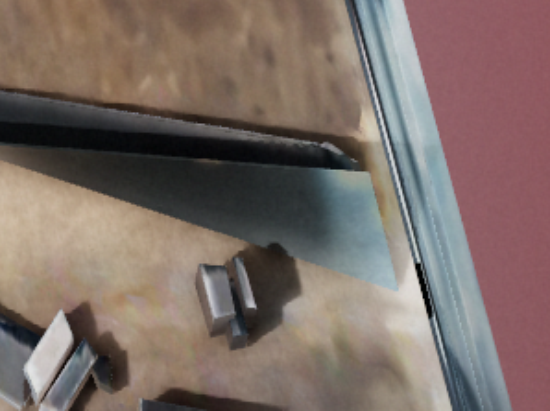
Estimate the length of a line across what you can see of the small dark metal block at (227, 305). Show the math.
Real size ~ 6.3 cm
Edges: (217, 265), (239, 348)
Size in pixels = sqrt((239 - 217)**2 + (348 - 265)**2) = 86 px
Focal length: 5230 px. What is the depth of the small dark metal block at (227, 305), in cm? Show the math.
Depth = focal length * real size / size in pixels = 5230 * 6.3 / 86 = 383.1 cm
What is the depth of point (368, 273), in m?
3.715
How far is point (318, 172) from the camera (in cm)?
368.2
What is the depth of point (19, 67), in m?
3.773
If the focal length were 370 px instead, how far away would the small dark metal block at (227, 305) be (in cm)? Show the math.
Depth = focal length * real size / size in pixels = 370 * 6.3 / 86 = 27.1 cm
